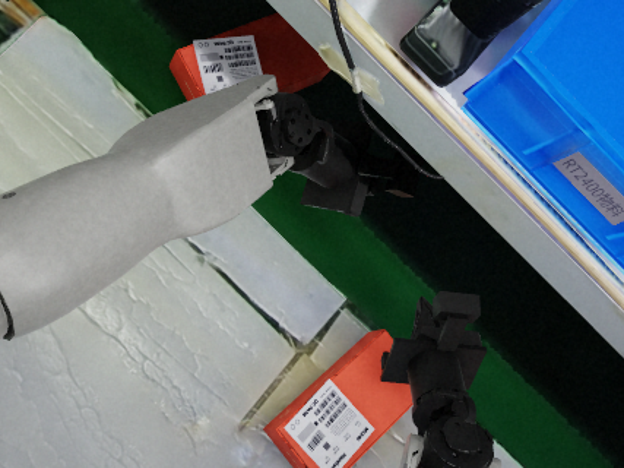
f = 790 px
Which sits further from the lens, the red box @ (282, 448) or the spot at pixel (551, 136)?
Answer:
The red box @ (282, 448).
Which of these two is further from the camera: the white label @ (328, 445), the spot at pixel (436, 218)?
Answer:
The spot at pixel (436, 218).
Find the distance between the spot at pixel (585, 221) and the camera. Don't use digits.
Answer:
Twenty-four inches.
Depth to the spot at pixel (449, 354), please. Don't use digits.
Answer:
Thirty-three inches.
